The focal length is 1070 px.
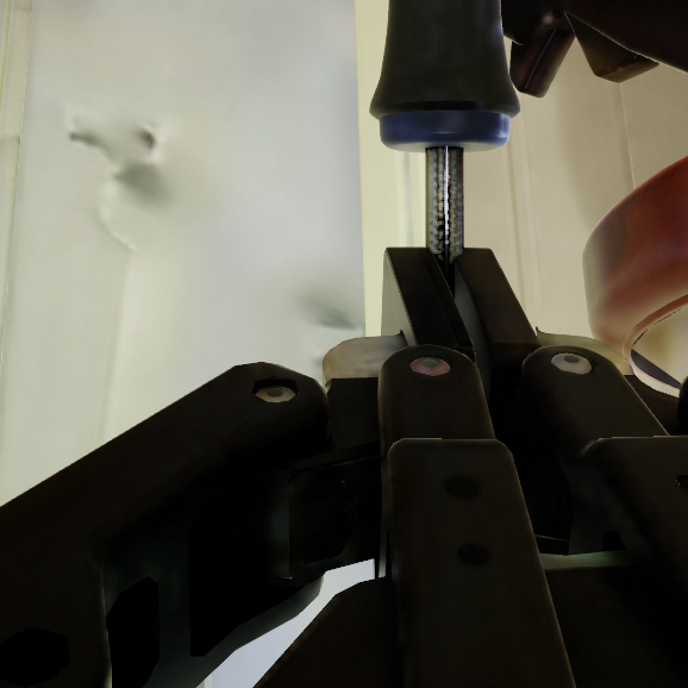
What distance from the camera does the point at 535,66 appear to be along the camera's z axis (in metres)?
0.368

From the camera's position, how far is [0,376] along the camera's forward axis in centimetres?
144.3

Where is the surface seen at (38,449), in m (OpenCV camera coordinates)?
(-0.409, 0.137, 1.460)

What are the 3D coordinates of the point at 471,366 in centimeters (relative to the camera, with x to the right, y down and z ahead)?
(1.5, 0.2, 12.8)

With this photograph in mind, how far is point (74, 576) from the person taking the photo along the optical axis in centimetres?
9.2

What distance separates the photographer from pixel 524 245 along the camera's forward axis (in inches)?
24.59

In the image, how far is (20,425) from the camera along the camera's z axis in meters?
1.450

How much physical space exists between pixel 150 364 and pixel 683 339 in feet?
4.120

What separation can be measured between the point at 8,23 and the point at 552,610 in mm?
1581

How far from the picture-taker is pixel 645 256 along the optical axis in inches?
13.53

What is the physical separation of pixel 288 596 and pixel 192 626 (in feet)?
0.037

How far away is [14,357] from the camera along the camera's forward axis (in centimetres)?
145.9

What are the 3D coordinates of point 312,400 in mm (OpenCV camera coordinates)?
(-4, 6, 119)

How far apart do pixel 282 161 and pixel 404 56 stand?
1.675 m

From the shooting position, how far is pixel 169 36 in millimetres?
1707

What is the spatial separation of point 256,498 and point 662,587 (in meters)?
0.045

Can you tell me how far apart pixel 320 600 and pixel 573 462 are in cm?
161.8

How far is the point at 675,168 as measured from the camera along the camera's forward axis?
32.9 cm
